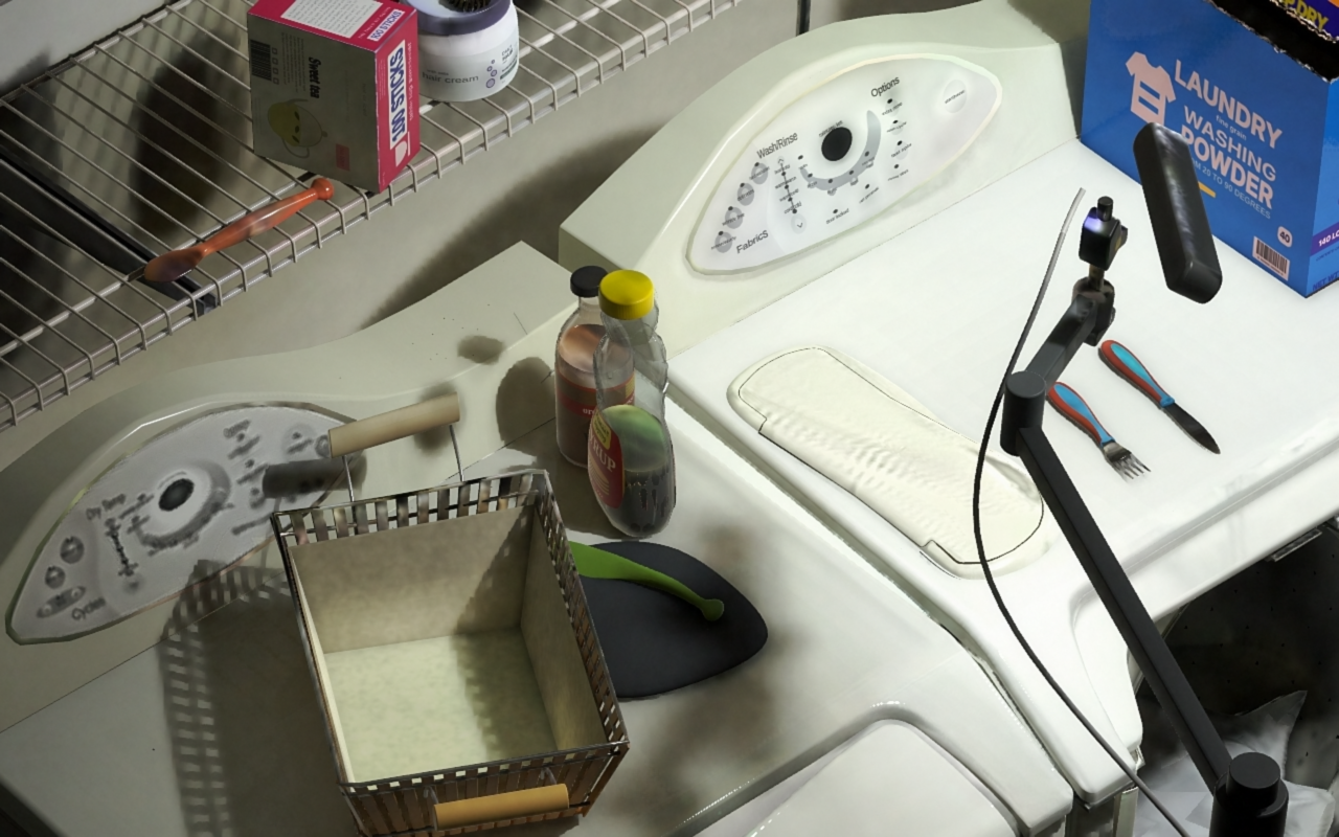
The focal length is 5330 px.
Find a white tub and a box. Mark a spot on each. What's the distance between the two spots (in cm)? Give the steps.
White tub: pixel (489, 69), depth ≈ 427.0 cm
Box: pixel (355, 119), depth ≈ 416.0 cm
Offset across the image ≈ 11.1 cm
Depth offset = 427.0 - 416.0 = 11.0 cm
Distance = √(offset across the image² + depth offset²) = √(11.1² + 11.0²) = 15.6 cm
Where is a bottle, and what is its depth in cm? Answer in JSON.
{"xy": [637, 414], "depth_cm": 428.4}
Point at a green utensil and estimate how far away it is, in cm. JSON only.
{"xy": [597, 562], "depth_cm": 431.4}
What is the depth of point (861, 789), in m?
4.20
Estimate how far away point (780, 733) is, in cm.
420.2
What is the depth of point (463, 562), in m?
4.26
